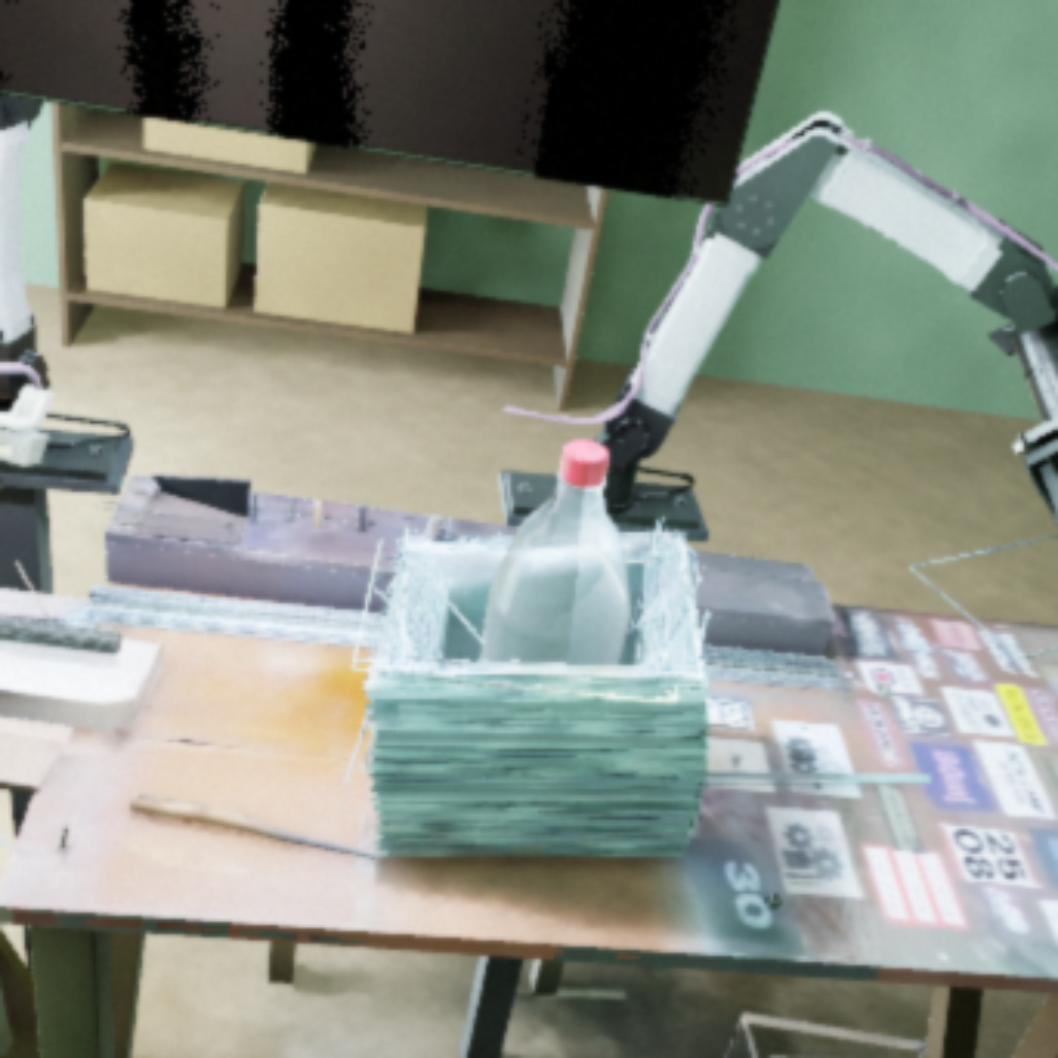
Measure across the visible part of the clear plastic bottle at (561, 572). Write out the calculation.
Actual size ≈ 8.7 cm
Edge pixels: (501, 565), (627, 581)
Apparent size = √((627 − 501)² + (581 − 565)²) = 127 px
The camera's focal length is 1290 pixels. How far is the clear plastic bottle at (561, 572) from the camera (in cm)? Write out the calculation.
Distance from the camera = focal length × actual size ÷ apparent size = 1290 × 8.7 ÷ 127 = 88.4 cm
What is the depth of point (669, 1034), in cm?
211.3
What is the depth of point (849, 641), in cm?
129.7
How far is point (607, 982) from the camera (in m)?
2.177
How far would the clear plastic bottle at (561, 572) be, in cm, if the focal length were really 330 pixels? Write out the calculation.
Distance from the camera = focal length × actual size ÷ apparent size = 330 × 8.7 ÷ 127 = 22.6 cm
